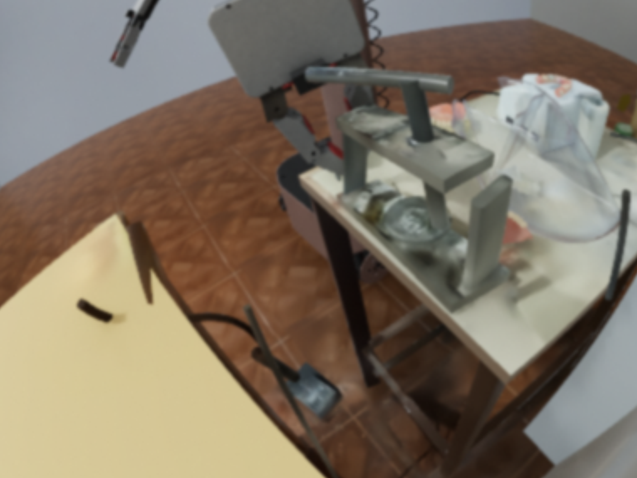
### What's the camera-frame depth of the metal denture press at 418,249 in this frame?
14.4 inches

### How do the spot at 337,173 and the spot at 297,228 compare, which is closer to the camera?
The spot at 337,173

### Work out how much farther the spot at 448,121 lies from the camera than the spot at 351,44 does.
4.1 inches

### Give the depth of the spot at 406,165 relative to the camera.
11.3 inches

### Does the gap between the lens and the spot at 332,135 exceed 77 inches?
No

